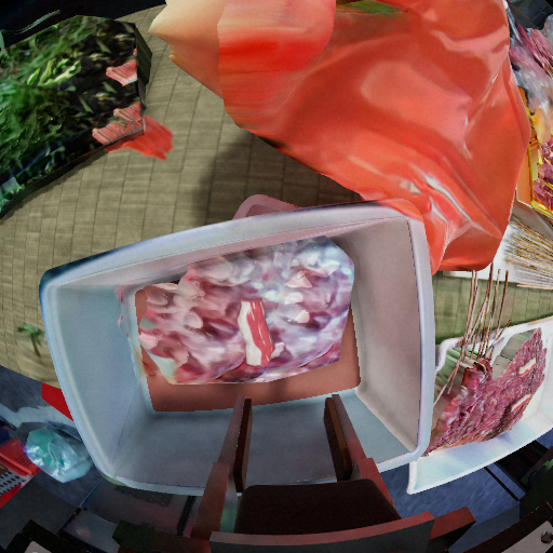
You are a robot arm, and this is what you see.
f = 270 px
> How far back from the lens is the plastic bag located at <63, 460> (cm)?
Maybe 91.2 centimeters.
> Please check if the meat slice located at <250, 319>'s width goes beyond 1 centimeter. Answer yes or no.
Yes
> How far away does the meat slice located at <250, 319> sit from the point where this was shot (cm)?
Maybe 18.5 centimeters.
